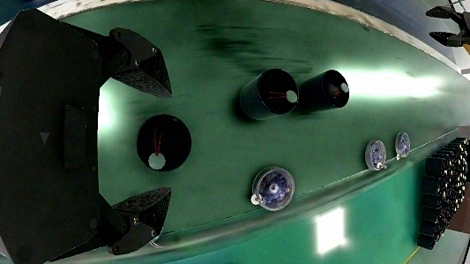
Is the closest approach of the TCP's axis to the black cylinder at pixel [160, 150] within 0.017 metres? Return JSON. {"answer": false}
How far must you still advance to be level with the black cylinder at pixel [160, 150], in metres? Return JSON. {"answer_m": 0.025}
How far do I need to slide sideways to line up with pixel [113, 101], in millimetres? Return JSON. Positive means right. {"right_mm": -120}
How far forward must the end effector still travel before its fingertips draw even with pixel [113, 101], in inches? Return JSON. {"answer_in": 1.6}
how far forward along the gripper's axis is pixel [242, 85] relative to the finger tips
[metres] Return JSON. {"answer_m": 0.128}
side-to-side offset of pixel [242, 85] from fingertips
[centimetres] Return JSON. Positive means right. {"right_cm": 5.4}
